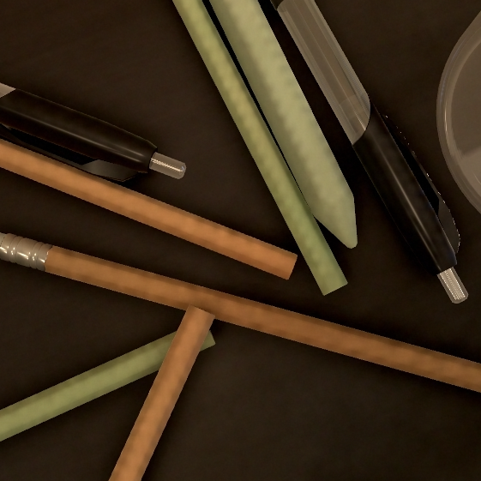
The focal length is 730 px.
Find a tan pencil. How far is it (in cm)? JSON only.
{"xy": [351, 345], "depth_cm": 19.1}
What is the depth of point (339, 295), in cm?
20.0
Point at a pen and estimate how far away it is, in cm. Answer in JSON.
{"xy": [417, 211], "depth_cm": 19.2}
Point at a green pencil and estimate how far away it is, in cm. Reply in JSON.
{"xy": [221, 70], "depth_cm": 20.1}
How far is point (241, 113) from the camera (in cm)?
20.0
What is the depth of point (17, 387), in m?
0.197
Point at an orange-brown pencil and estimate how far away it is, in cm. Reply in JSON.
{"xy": [192, 327], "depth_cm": 18.5}
